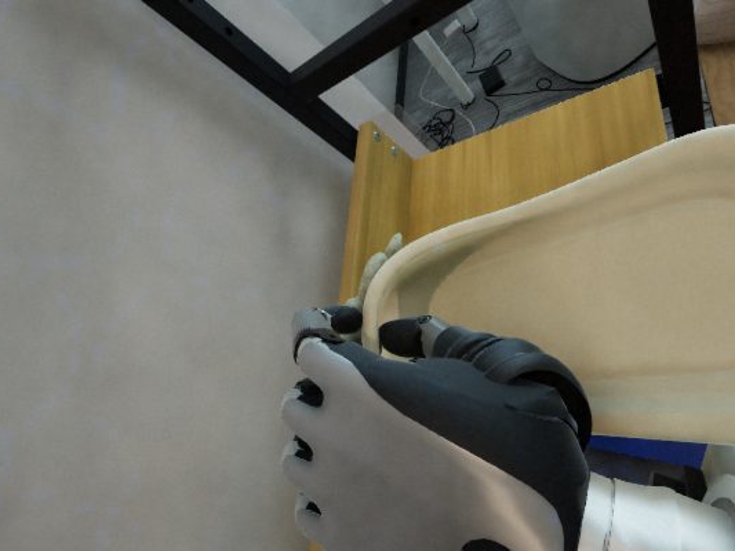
**Question:** What's the depth to the spot at x=657, y=175? Roughly is fine.
**Answer:** 12 cm

**Question:** what depth is the spot at x=83, y=142 at
Roughly is fine.
**Answer:** 27 cm

**Question:** Of the spot at x=331, y=393 and the spot at x=174, y=504, which lies nearer to the camera?
**Answer:** the spot at x=331, y=393

**Question:** Checking: how far is the spot at x=677, y=254 from the spot at x=83, y=142? Roughly is fine.
**Answer:** 33 cm

**Question:** Depth to the spot at x=414, y=471, please. Roughly is fine.
**Answer:** 11 cm

